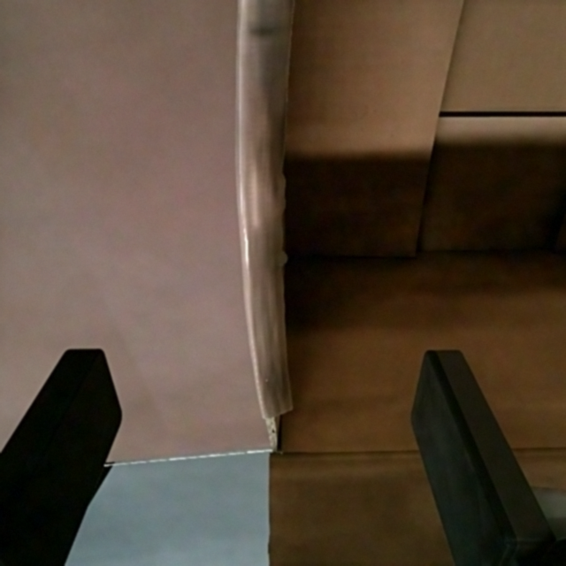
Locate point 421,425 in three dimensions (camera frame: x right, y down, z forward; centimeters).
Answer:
(2.8, 2.9, 8.8)

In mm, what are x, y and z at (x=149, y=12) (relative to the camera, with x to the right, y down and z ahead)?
(-86, -175, 280)

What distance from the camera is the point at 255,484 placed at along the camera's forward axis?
178.8 centimetres

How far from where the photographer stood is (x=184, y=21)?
0.282 meters

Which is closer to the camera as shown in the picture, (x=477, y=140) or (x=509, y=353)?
(x=509, y=353)

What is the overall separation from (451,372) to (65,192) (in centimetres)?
34.6

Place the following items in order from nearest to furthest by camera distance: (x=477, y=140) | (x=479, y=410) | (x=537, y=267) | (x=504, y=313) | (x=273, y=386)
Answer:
(x=479, y=410) < (x=273, y=386) < (x=504, y=313) < (x=477, y=140) < (x=537, y=267)

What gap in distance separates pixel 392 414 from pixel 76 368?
17.7 cm

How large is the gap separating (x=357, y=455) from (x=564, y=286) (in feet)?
0.726

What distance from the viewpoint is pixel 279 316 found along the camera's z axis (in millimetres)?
169

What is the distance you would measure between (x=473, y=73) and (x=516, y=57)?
0.093 feet

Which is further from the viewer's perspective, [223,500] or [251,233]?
[223,500]

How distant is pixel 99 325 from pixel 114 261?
0.077 meters

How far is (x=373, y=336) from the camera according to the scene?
272mm

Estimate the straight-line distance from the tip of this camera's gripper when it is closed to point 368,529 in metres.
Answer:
0.131

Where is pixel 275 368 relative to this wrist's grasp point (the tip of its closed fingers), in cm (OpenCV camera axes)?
(0.1, 1.8, 8.6)

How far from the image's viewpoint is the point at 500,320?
0.284 m

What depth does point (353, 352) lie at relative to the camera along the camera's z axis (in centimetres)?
26.0

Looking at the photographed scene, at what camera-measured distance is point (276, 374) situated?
0.604 ft

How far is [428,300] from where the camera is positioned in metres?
0.305

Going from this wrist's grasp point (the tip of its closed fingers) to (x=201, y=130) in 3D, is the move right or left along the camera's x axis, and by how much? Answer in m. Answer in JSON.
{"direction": "left", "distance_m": 0.056}

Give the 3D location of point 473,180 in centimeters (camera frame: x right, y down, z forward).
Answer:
(14.7, -7.9, 33.3)

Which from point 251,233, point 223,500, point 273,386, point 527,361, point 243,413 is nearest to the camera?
point 251,233

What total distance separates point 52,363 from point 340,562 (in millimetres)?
372

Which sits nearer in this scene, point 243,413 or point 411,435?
point 411,435

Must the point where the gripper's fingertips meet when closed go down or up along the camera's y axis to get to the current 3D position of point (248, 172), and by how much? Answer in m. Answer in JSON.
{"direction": "up", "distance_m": 0.053}

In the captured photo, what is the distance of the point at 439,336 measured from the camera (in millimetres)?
271
